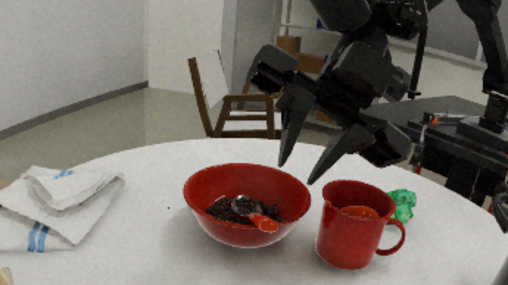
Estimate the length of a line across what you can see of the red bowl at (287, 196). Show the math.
Real size ≈ 14.6 cm
Opposite edges: (188, 205), (310, 205)
Size in pixels = 310 - 188 = 122 px
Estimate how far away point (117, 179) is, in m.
0.54
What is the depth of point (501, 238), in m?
0.47
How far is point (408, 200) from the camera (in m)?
0.48
